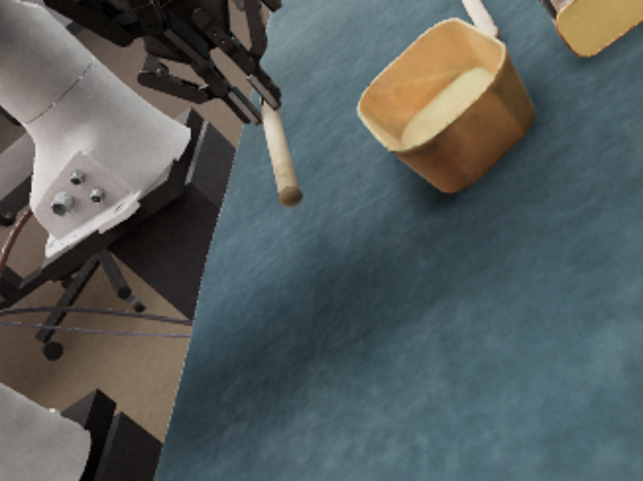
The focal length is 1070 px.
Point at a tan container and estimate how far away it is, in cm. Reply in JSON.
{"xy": [417, 106], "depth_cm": 92.0}
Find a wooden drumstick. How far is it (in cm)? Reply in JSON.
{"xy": [274, 138], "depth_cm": 86.3}
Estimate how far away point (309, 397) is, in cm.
73.0
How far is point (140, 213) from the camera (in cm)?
120.8
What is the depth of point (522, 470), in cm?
55.4
